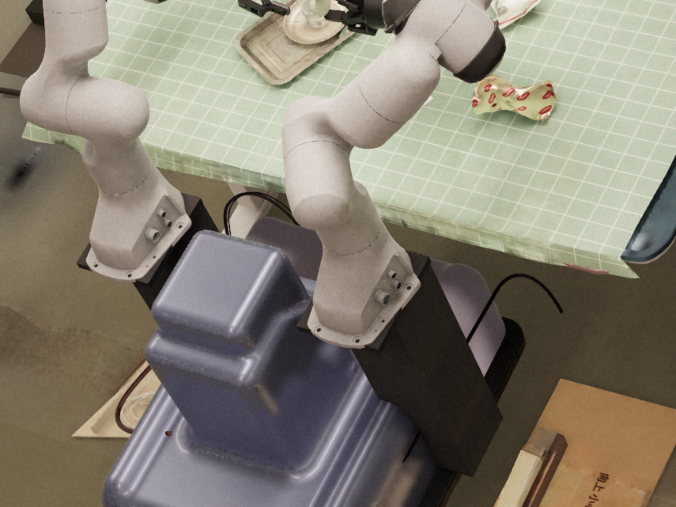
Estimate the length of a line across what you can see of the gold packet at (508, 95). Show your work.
Physical size ≈ 15.1 cm
Edges: (472, 92), (554, 101)
Size in the image = √((554 − 472)² + (101 − 92)²) = 82 px
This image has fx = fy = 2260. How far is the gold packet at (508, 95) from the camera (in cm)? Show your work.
Depth = focal length × physical size / size in the image = 2260 × 15.1 / 82 = 416.2 cm
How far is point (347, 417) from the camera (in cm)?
428.8
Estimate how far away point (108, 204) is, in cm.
418.2
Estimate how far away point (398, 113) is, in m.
3.619
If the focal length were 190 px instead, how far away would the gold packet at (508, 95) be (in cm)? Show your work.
Depth = focal length × physical size / size in the image = 190 × 15.1 / 82 = 35.0 cm
